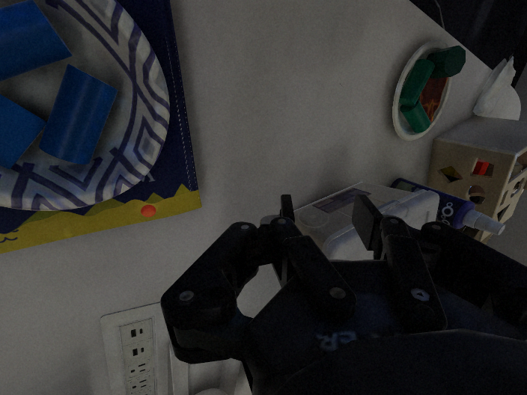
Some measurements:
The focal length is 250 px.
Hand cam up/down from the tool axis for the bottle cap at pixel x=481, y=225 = down
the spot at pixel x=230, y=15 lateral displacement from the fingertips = 76 mm left
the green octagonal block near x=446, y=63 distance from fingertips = 368 mm
